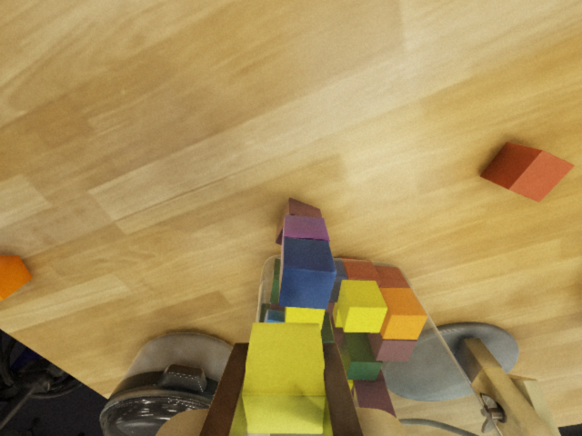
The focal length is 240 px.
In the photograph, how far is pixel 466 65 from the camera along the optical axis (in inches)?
5.28

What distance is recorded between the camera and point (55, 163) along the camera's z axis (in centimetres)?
15.9

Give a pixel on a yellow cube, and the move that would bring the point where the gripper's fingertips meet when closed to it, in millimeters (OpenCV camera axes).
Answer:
[279,366], offset (-2, -11, -15)

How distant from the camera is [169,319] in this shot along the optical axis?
0.235m

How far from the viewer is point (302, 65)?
0.133 meters

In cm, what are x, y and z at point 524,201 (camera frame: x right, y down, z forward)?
(17.4, -1.3, 17.6)

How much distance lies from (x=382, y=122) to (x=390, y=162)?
2.7cm

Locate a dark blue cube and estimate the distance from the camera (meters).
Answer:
(310,292), 0.113 meters

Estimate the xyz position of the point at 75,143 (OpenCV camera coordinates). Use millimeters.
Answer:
(-140, -48, 153)

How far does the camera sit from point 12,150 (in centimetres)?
15.4

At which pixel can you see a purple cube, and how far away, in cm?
(293, 222), 14.1 cm

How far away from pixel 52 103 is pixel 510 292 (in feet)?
1.266

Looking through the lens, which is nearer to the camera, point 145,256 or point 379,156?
point 379,156

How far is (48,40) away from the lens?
0.127 meters

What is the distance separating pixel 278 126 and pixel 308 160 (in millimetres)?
29

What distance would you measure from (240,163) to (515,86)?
0.173 m

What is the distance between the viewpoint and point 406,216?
0.594 ft

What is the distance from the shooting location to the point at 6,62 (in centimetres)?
13.1

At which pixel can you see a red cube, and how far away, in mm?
(536, 180), 140 mm

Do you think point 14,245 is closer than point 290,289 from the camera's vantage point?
No

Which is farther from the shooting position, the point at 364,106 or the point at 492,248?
the point at 492,248
